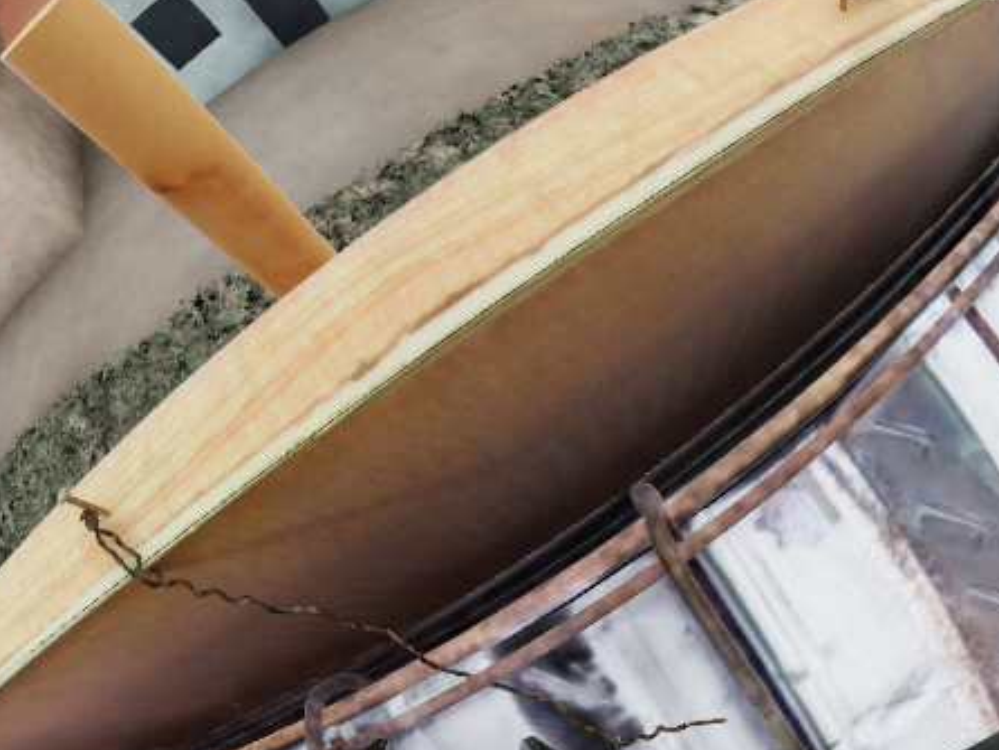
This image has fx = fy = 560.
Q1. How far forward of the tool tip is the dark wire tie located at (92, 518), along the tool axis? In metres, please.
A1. Around 0.05 m

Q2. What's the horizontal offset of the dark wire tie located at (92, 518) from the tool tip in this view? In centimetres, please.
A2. Left 11 cm

